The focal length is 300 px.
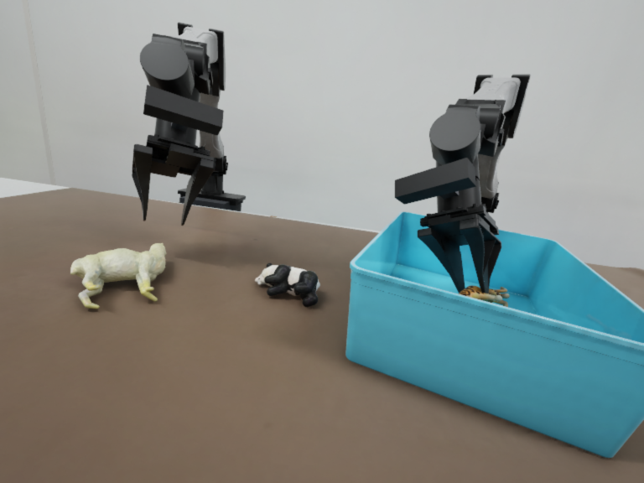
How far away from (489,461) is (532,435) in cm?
5.6

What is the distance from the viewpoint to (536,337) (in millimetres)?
225

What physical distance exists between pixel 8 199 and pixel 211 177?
452 millimetres

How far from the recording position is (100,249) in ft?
1.594

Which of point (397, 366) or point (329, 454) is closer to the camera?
point (329, 454)

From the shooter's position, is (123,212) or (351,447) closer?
(351,447)

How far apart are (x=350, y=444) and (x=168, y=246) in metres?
0.452

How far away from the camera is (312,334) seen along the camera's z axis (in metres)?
0.338

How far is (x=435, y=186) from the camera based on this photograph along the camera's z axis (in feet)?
1.150

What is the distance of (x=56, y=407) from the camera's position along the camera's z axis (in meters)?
0.220

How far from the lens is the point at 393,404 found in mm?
259

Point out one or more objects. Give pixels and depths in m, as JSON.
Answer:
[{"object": "cream white animal toy", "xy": [94, 268], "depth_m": 0.349}]

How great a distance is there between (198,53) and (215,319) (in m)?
0.403

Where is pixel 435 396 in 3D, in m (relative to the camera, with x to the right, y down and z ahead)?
(0.103, 0.141, 0.274)

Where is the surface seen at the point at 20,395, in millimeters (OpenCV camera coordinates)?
(-225, 115, 225)

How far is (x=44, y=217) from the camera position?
59.6 centimetres

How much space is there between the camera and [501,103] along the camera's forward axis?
1.453 ft

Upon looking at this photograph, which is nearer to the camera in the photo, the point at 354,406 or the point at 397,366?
the point at 354,406
